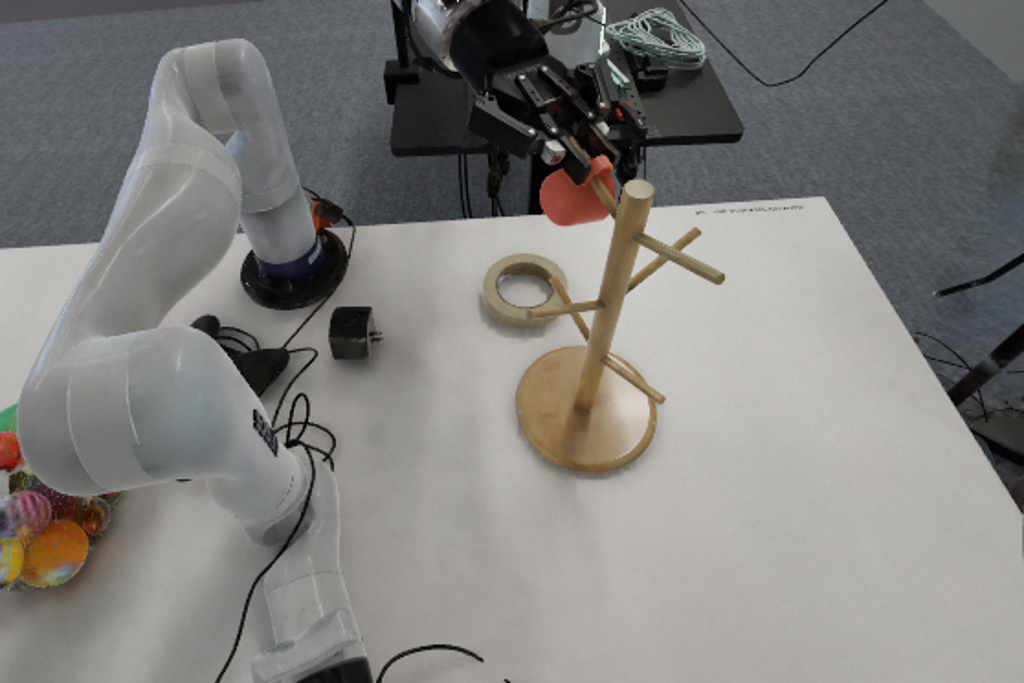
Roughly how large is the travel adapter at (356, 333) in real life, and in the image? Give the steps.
True size: about 6.8 cm
Edges: (328, 333), (381, 333)
Apparent size = 381 - 328 = 53 px
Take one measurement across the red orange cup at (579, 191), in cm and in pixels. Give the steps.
True size: about 6.3 cm
Edges: (539, 198), (614, 186)
Apparent size = sqrt((614 - 539)^2 + (198 - 186)^2) = 76 px
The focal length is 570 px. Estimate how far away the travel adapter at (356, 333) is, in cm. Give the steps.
Distance = focal length * true size / apparent size = 570 * 6.8 / 53 = 73.1 cm
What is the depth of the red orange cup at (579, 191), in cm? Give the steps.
Distance = focal length * true size / apparent size = 570 * 6.3 / 76 = 47.2 cm
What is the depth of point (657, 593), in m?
0.557
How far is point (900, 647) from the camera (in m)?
0.514
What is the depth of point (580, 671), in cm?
52.4
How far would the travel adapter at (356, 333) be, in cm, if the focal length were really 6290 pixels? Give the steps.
Distance = focal length * true size / apparent size = 6290 * 6.8 / 53 = 807.0 cm
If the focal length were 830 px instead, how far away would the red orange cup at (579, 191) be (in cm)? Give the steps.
Distance = focal length * true size / apparent size = 830 * 6.3 / 76 = 68.8 cm
